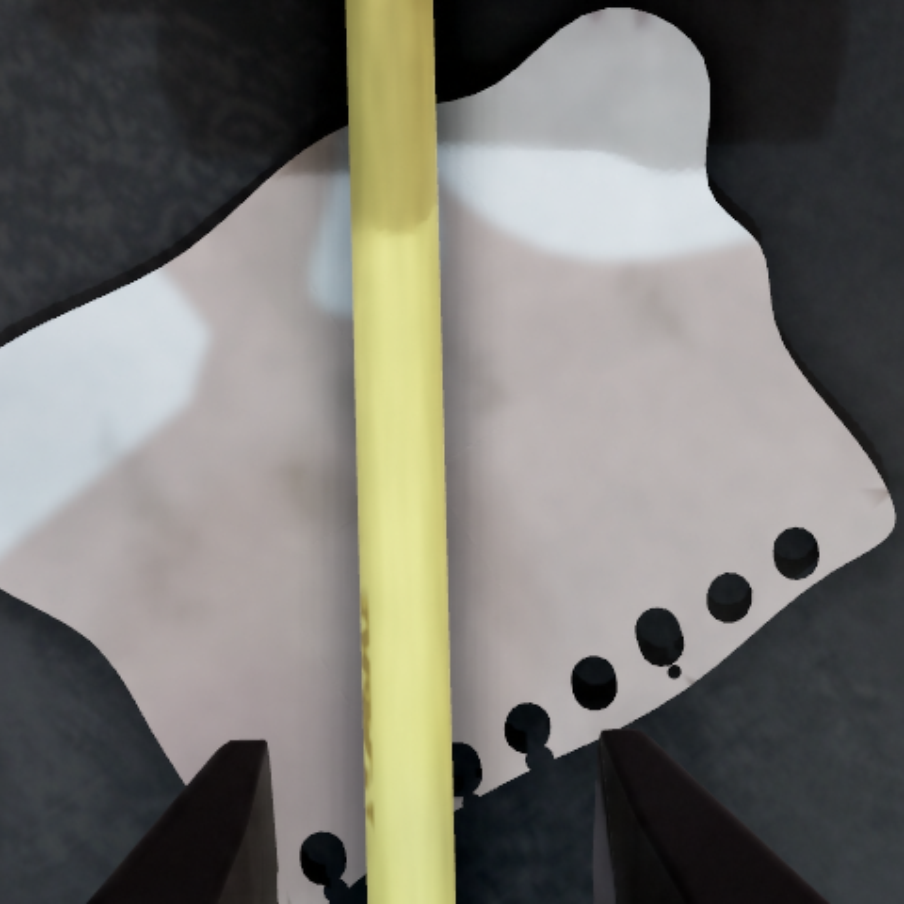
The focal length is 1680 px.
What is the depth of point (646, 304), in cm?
18.2
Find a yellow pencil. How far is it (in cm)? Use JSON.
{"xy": [415, 366], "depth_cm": 17.3}
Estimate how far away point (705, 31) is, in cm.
18.5
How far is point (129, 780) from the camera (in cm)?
18.2
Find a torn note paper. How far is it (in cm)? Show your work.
Location: (637, 302)
Endpoints: (450, 102), (697, 679)
Span in pixels = √((697 − 450)² + (679 − 102)²) = 628 px
Physical span ≈ 6.8 cm
Distance from the camera = focal length × physical span / span in pixels = 1680 × 6.8 / 628 = 18.2 cm
